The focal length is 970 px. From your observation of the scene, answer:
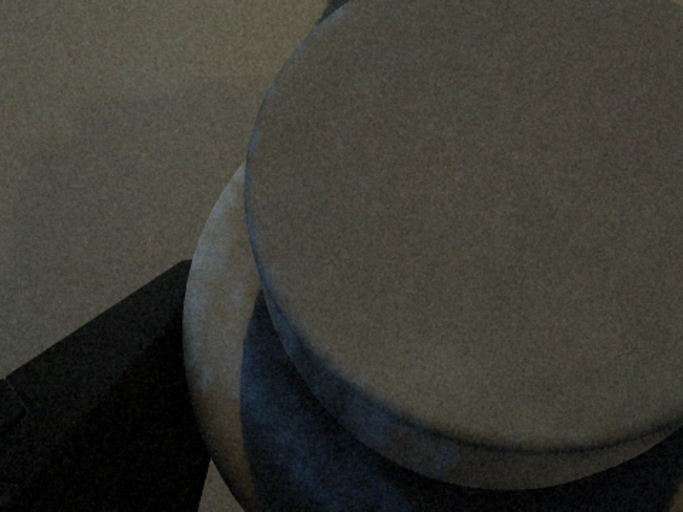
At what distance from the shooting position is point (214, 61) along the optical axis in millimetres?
210

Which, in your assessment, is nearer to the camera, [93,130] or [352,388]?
[352,388]

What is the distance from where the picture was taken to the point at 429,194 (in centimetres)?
6.5

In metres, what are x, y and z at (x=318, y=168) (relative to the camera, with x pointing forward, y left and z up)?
(0.066, 0.002, 0.006)

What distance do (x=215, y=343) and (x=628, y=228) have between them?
1.49 inches

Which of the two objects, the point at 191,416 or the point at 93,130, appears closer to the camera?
the point at 191,416

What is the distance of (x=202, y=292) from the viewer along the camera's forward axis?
3.45 inches

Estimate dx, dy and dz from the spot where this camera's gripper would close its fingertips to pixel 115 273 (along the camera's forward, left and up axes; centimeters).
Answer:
(7.6, 5.6, 0.1)

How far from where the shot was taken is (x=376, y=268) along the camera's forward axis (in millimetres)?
63

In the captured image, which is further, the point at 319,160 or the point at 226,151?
the point at 226,151

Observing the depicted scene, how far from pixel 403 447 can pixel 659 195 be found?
24mm

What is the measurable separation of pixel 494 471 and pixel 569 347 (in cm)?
1.0

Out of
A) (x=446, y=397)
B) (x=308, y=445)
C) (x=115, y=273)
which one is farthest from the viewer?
(x=115, y=273)

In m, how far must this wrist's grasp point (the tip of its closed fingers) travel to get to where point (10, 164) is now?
0.120

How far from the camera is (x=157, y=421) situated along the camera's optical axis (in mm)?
87

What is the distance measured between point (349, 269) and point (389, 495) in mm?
24

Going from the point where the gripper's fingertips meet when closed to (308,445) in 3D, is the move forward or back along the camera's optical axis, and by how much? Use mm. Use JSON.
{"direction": "back", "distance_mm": 35}

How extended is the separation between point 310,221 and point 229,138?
0.141 m

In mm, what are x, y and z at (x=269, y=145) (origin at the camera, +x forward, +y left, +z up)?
(67, 5, 8)

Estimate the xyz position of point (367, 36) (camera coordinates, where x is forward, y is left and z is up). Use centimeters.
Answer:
(7.0, -0.2, 1.6)

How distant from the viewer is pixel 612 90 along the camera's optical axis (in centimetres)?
6.8

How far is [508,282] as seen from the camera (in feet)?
0.204

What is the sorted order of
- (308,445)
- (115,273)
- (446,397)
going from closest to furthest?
(446,397) < (308,445) < (115,273)

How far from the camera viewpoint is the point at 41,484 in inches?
2.57

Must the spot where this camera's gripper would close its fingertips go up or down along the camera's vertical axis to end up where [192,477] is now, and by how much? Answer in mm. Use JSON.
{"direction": "down", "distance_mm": 18}

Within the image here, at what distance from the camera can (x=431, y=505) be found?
0.077 m
